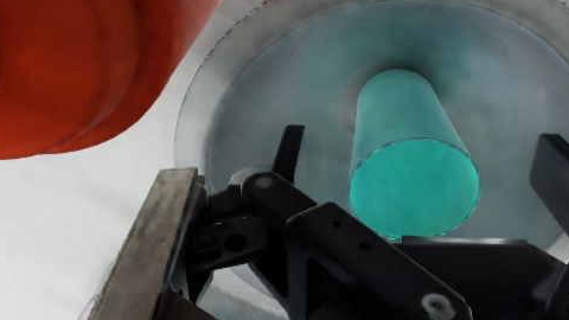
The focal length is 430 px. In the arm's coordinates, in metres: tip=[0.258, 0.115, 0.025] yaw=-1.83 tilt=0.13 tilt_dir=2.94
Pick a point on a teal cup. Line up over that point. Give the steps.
Teal cup: at (397, 151)
Going straight down, the gripper lands at: (402, 90)
Gap right in the image ≈ -0.001 m
Gap up in the image ≈ -0.028 m
Image right, in the arm's axes = (cos(yaw), sin(yaw)) = (cos(-1.83), sin(-1.83)) = (-0.256, -0.967)
Image up, in the arm's axes = (-sin(yaw), cos(yaw)) = (0.967, -0.256)
Move = gap right × image right + gap up × image up = -0.001 × (-0.256, -0.967) + (-0.028) × (0.967, -0.256) = (-0.027, 0.008) m
Target = tip + move = (0.258, 0.115) + (-0.027, 0.008) = (0.231, 0.123) m
Distance to move = √((-0.027)² + 0.008²) = 0.028 m
Lined up before the move (within 0.02 m)? 0.028 ≥ 0.02, so no
